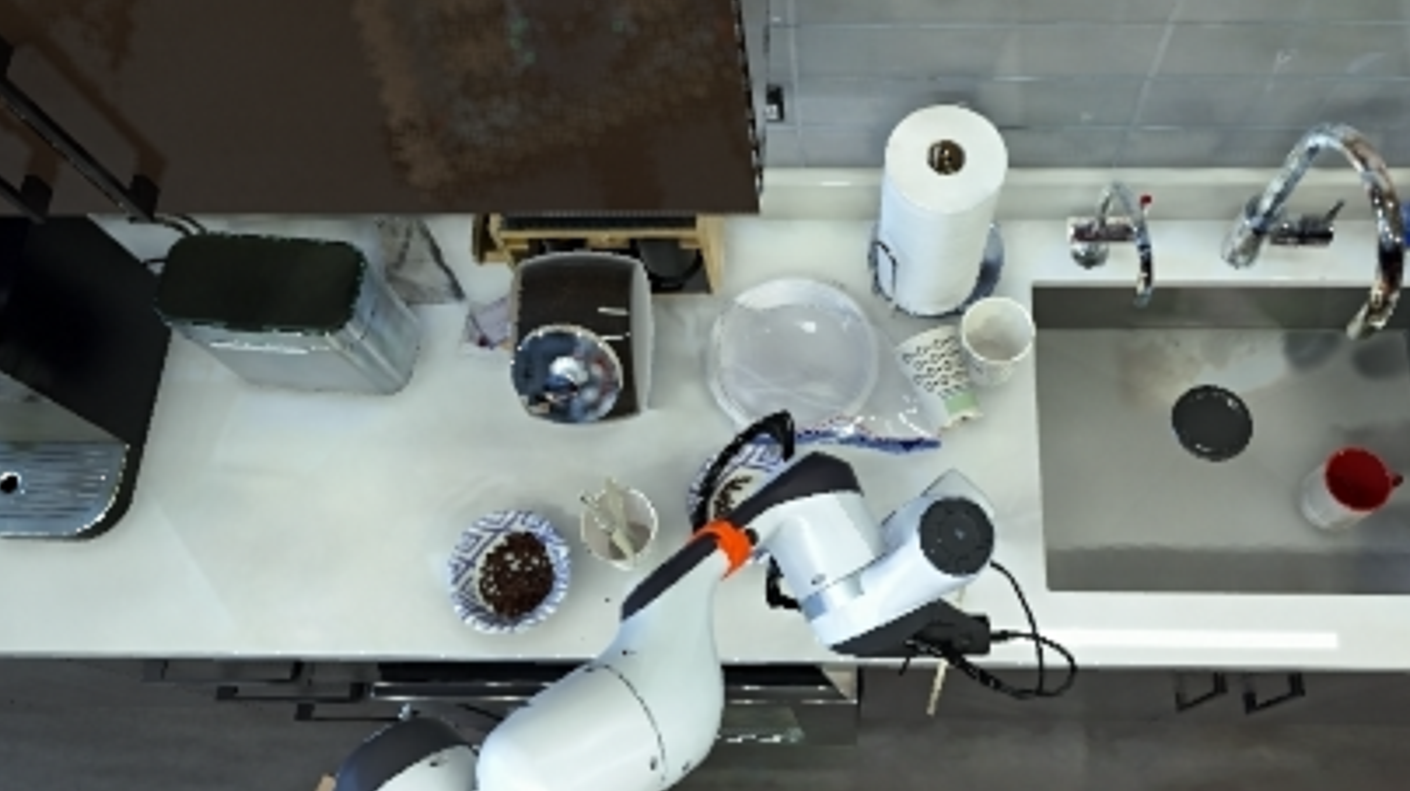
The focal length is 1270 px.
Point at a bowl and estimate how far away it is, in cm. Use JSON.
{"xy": [498, 523], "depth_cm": 157.6}
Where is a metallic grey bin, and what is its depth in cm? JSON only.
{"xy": [313, 334], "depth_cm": 147.9}
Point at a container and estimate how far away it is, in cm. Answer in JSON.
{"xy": [586, 288], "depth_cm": 151.1}
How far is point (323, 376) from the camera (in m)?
1.621
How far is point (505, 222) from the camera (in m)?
1.545
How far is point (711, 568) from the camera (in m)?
1.026
